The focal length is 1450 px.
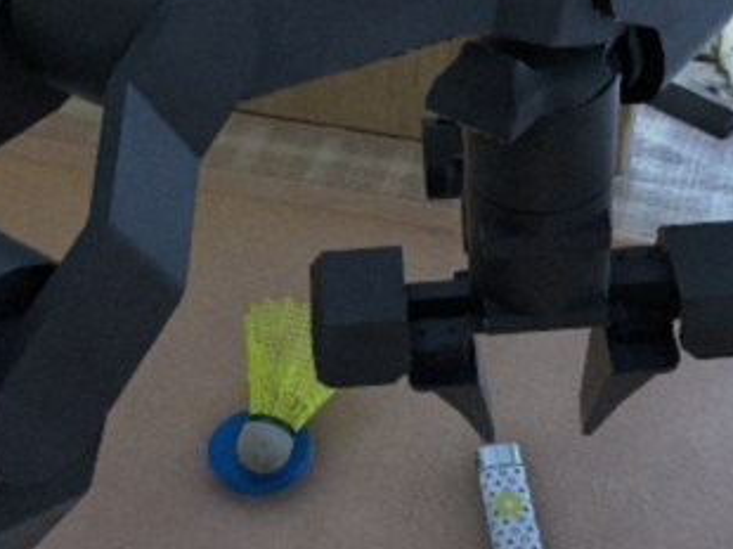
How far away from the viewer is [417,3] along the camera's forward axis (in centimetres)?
40.5

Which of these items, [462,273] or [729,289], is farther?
[462,273]

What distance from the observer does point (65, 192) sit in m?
0.924

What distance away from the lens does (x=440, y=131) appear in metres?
0.611

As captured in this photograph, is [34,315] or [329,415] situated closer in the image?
[34,315]

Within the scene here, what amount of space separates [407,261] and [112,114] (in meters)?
0.545

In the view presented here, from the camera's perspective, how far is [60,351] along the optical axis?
0.305 meters

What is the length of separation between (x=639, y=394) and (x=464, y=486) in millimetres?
111

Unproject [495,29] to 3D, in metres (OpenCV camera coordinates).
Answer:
(0.039, -0.074, 0.444)

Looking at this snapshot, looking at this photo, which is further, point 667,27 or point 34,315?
point 667,27

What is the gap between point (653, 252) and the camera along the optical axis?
1.999 feet

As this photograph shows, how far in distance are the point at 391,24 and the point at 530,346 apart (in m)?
0.419

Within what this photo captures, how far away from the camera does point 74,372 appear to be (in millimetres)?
312

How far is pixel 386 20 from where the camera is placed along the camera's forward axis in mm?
396

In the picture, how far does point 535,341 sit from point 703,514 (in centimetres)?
14.5

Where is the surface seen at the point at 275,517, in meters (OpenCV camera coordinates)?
(-0.046, 0.121, 0.725)

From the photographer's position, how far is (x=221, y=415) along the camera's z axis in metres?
0.778

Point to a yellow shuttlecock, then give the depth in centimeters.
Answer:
[275,429], 71.5 centimeters
